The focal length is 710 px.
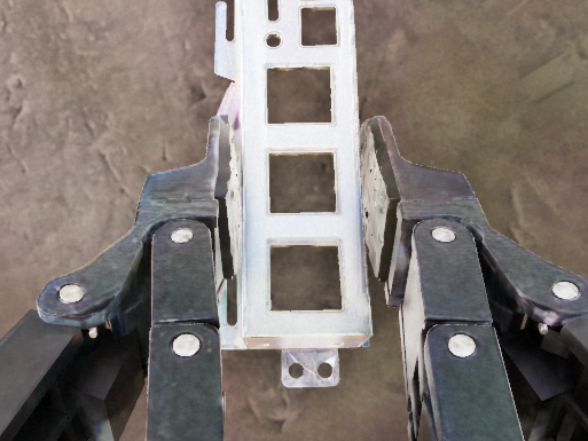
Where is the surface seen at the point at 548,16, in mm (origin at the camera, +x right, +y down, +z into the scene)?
(72, -58, 205)

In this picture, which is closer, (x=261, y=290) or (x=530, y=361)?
(x=530, y=361)

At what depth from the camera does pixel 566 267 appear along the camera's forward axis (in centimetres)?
18.4

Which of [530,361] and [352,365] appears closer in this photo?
[530,361]

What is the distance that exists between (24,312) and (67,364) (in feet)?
0.252

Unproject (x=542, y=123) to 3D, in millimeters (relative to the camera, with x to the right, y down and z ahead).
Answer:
(67, -26, 195)

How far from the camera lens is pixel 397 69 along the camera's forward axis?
19.7 cm

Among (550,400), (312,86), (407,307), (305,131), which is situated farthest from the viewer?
(312,86)

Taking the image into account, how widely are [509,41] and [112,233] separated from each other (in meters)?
0.121

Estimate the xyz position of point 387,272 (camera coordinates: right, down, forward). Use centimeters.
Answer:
(1.8, 1.0, 14.0)

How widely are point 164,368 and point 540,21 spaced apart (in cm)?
16.0

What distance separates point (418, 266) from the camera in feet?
0.373

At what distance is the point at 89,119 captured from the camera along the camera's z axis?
188 mm

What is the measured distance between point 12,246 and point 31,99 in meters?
0.041

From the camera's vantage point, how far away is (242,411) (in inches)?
6.66

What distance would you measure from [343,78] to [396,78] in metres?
0.042

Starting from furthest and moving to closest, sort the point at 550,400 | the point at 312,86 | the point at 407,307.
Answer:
the point at 312,86, the point at 407,307, the point at 550,400

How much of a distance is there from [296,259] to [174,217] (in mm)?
61

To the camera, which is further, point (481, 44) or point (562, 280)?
point (481, 44)

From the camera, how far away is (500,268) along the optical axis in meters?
0.114

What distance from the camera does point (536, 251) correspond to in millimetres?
185

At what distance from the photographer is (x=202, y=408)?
0.089 m

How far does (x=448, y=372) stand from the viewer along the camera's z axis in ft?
0.312
